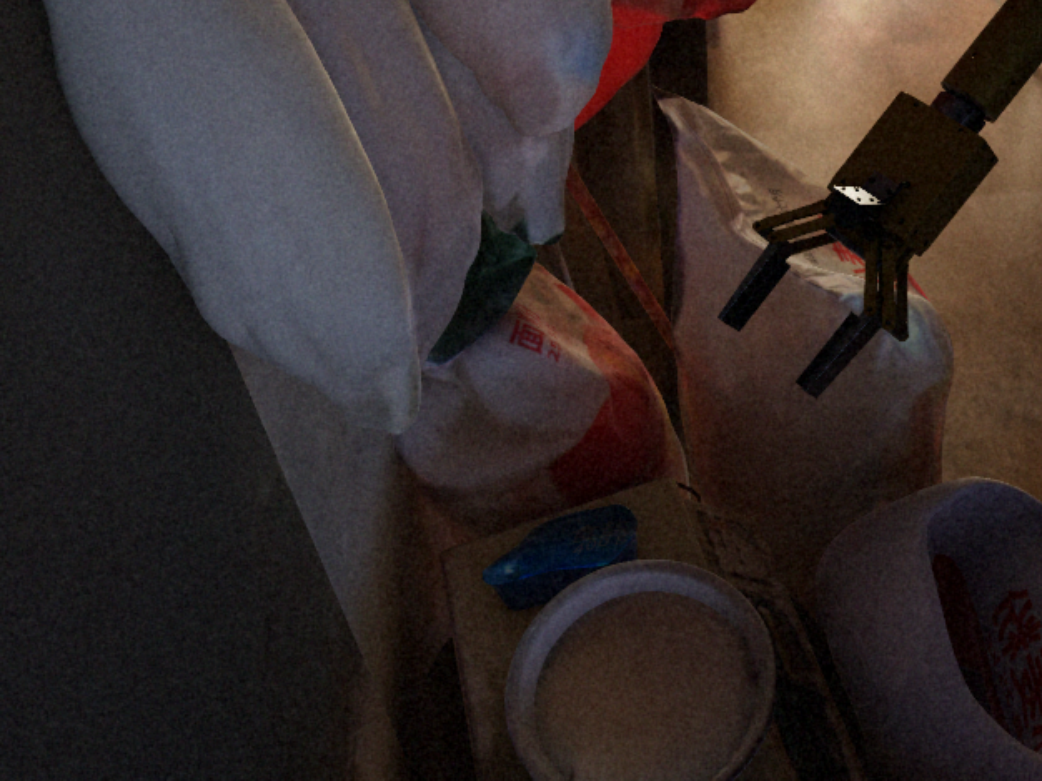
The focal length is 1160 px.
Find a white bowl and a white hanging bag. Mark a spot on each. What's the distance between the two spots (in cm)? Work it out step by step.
White bowl: pixel (603, 710), depth ~ 86.9 cm
White hanging bag: pixel (506, 175), depth ~ 83.5 cm
Gap across the image ~ 40.2 cm
Depth gap = 86.9 - 83.5 = 3.4 cm
Straight-line distance = sqrt(gap across the image**2 + depth gap**2) = sqrt(40.2**2 + 3.4**2) = 40.3 cm
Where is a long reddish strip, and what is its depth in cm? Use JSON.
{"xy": [575, 190], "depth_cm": 157.6}
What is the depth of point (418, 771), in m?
1.009
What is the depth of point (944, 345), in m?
1.133
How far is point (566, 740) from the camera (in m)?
0.857
